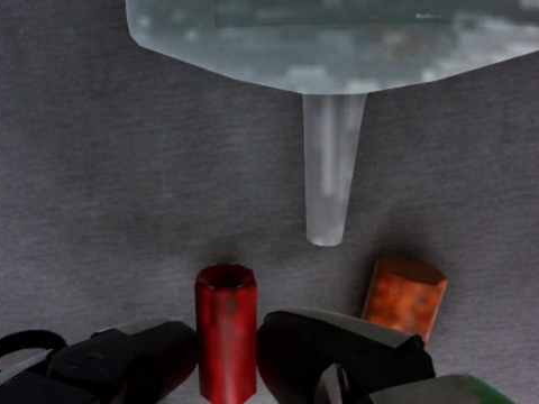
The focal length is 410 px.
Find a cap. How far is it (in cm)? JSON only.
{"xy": [224, 323], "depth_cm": 10.8}
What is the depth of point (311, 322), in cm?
10.6
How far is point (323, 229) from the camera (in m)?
0.076
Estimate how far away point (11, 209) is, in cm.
13.9
